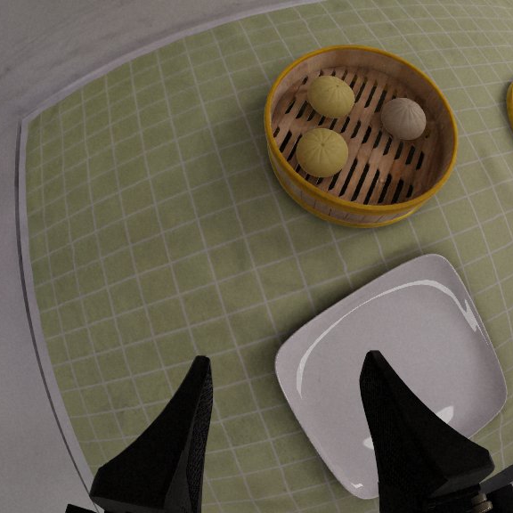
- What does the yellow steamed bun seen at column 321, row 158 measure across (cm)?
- 5.4cm.
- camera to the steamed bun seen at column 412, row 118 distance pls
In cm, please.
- 29.7cm.
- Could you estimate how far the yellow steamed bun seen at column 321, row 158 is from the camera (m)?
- 0.302m.
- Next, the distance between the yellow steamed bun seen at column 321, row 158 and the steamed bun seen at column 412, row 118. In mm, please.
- 118mm.
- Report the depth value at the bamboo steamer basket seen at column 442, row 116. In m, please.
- 0.311m.
